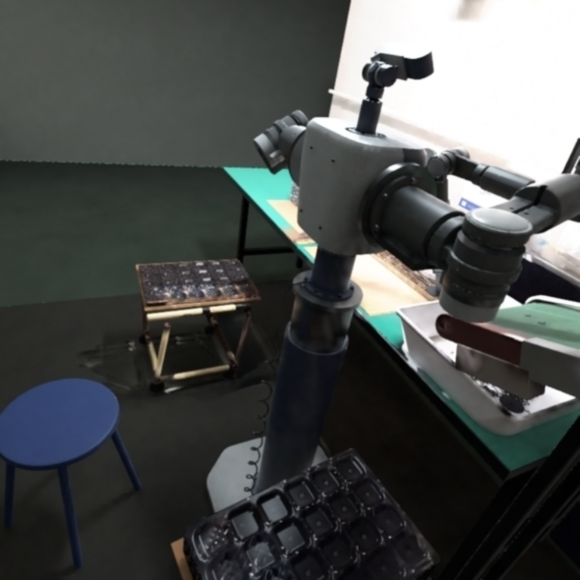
what is distance of point (457, 402) to the camera
[inches] Reply in plain English.
Answer: Point (457, 402) has a depth from the camera of 41.6 inches.
What's nearer the camera in this picture, the plastic-wrapped tray located at (215, 283) or point (331, 265)? Reply in plain English.
Answer: Measured from the camera, the closer of the plastic-wrapped tray located at (215, 283) and point (331, 265) is point (331, 265).
How far is point (303, 501) from me, looking through this camera (inches)? Reply in plain English.
Answer: The distance between the camera and point (303, 501) comes out to 38.4 inches.
Depth of point (285, 476) from the viewer (inches)? Reply in plain English.
Answer: The z-distance from the camera to point (285, 476) is 53.2 inches.
distance camera point (382, 165)
[inches] Reply in plain English.
Answer: The distance between the camera and point (382, 165) comes out to 30.2 inches.
